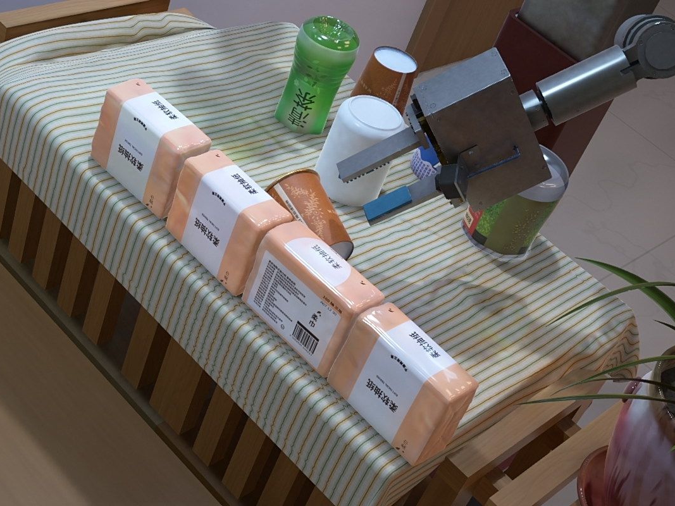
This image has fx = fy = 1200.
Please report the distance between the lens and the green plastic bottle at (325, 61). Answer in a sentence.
From the viewpoint of this photo, the green plastic bottle at (325, 61) is 128.2cm away.
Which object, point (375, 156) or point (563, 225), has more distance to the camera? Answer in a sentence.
Between point (563, 225) and point (375, 156), the one that lies farther from the camera is point (563, 225).
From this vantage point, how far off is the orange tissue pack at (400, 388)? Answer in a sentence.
The camera sees the orange tissue pack at (400, 388) at a depth of 100.3cm.
